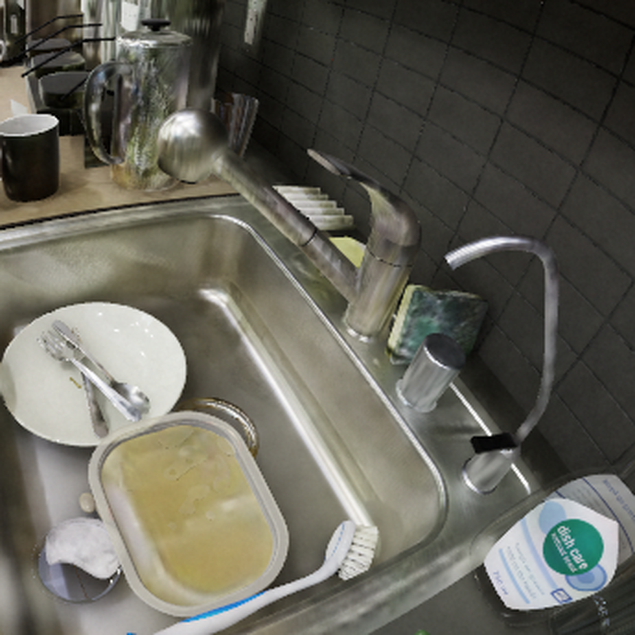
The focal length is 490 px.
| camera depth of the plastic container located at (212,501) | 16.6 in |
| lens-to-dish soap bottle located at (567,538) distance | 10.2 in |
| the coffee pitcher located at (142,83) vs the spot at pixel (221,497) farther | the coffee pitcher located at (142,83) |
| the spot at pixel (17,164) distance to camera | 19.9 in |
